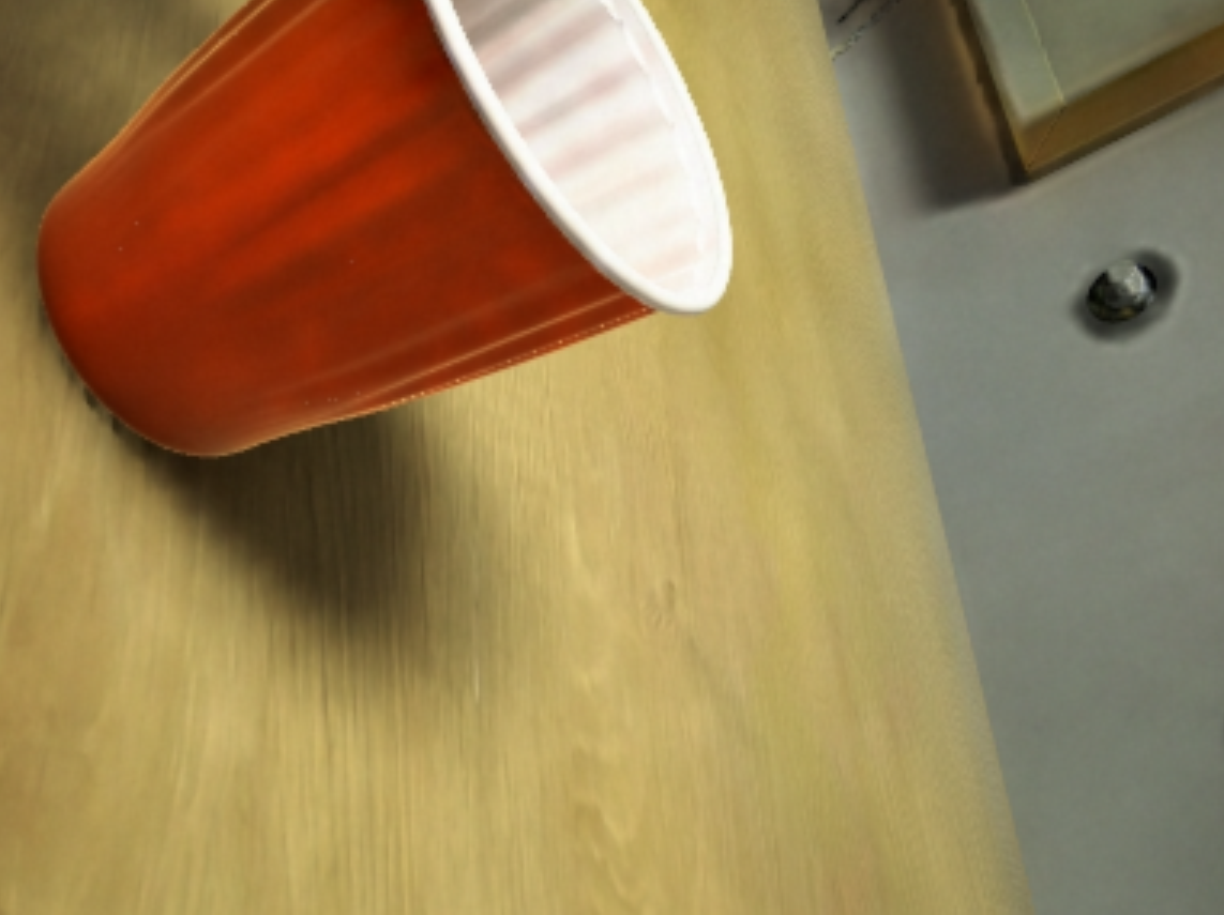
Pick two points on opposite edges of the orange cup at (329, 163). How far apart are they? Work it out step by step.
Actual span ≈ 13.2 cm
Edges: (35, 253), (671, 60)
Span in pixels = √((671 − 35)² + (253 − 60)²) = 665 px
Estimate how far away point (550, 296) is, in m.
0.276
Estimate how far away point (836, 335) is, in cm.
77.1
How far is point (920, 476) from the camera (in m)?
0.792
